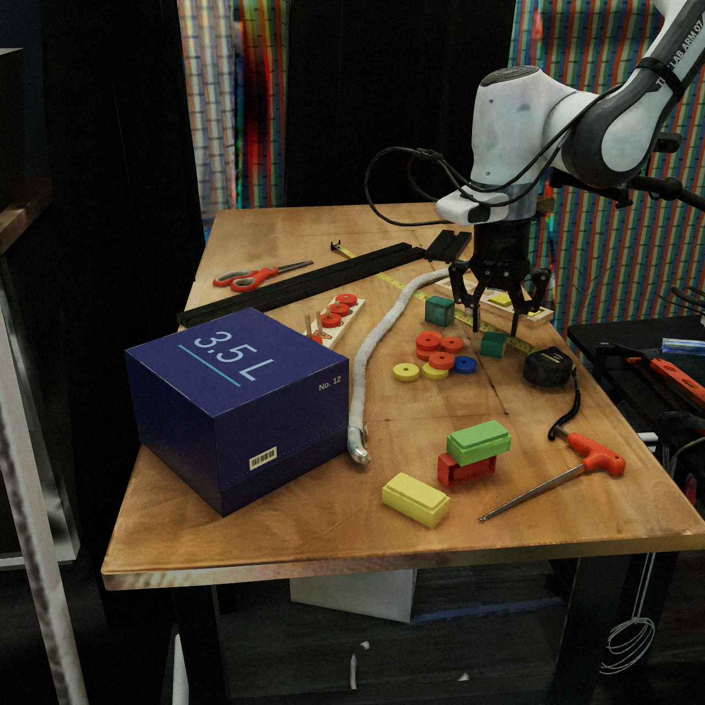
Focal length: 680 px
Is the camera more than 100 cm away from the orange handled screwdriver at [600, 457]?
[A] No [B] Yes
Answer:
A
Find the distance between the yellow toy brick at [417, 495] and the camera.
[A] 143.2 cm [B] 69.3 cm [C] 33.5 cm
Answer:
B
How far apart are the blue box at [242, 386] and the surface at [580, 452] in real space, point to point?
[A] 26.2 cm [B] 88.1 cm [C] 39.3 cm [D] 58.9 cm
Answer:
C
Identify the one closer to the camera: the green toy brick at [457, 445] or the long black rail at [402, 256].
[A] the long black rail [B] the green toy brick
Answer:
B
So how far away from us is the surface at [457, 242] in this picture?
[A] 528.9 cm [B] 272.6 cm [C] 72.4 cm [D] 140.5 cm
Answer:
D
Where along the depth axis is the surface at [580, 452], counting from the camera?
[A] 158.2 cm [B] 78.5 cm
Answer:
B
